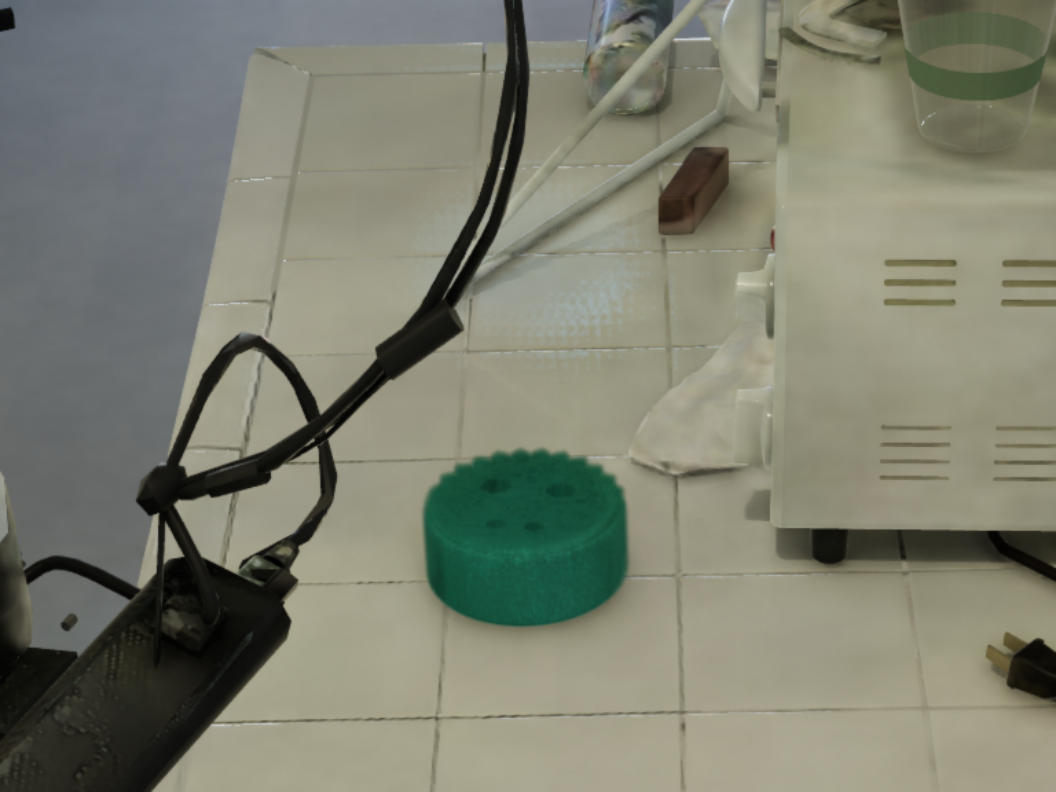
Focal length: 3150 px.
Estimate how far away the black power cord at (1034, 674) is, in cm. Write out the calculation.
Physical size ≈ 2.6 cm
Opposite edges: (1031, 694), (1042, 639)
Size in pixels = √((1042 − 1031)² + (694 − 639)²) = 56 px
Depth = focal length × physical size ÷ size in pixels = 3150 × 2.6 ÷ 56 = 146.2 cm
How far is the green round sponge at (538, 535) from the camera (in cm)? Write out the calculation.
Physical size ≈ 10.0 cm
Opposite edges: (422, 539), (629, 533)
Size in pixels = √((629 − 422)² + (539 − 533)²) = 207 px
Depth = focal length × physical size ÷ size in pixels = 3150 × 10.0 ÷ 207 = 152.2 cm
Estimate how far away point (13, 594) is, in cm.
96.8
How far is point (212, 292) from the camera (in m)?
1.799
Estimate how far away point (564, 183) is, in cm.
190.9
